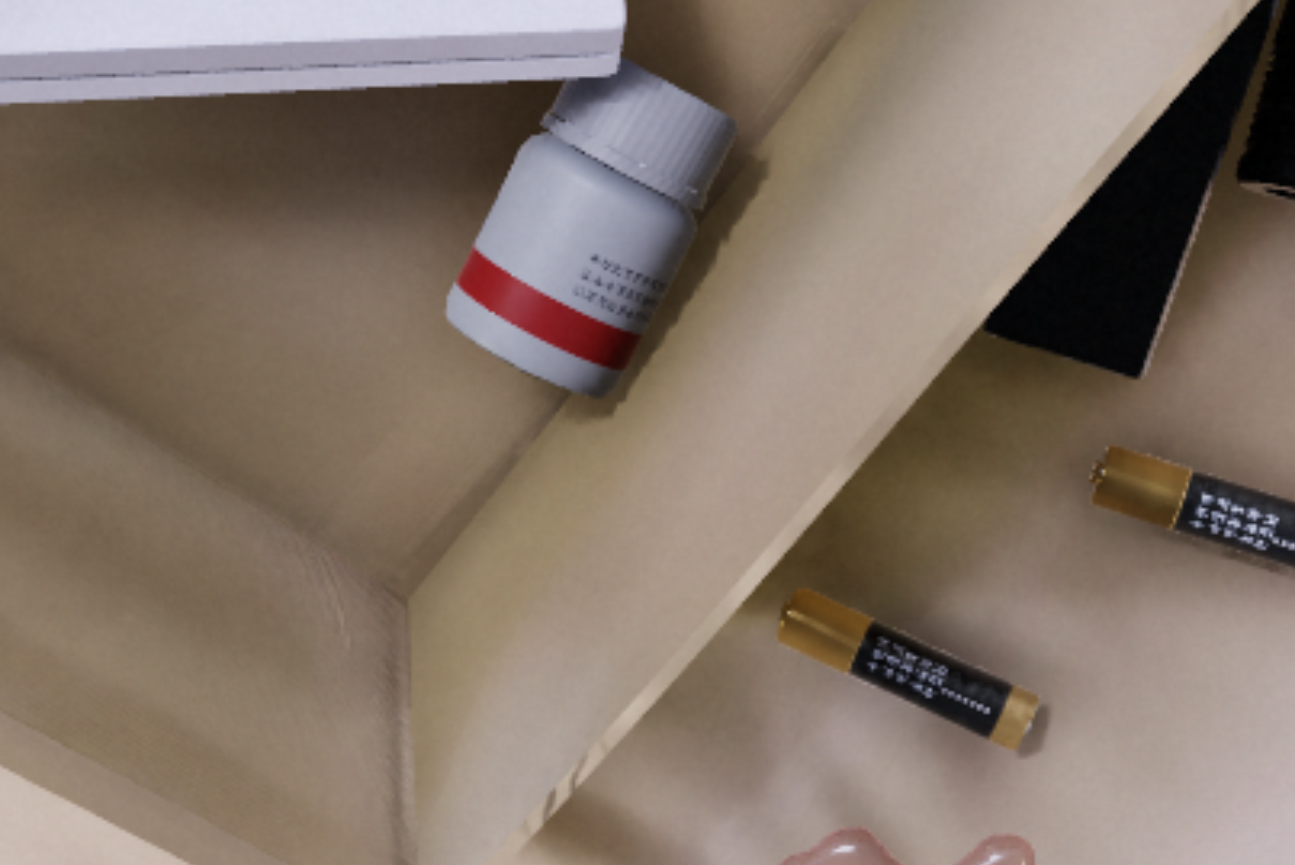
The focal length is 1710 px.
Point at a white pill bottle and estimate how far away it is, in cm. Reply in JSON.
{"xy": [551, 297], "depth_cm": 25.3}
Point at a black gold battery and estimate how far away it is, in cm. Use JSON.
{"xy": [1190, 500], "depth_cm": 26.8}
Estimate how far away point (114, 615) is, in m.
0.226
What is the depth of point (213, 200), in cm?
27.0
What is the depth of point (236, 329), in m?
0.279
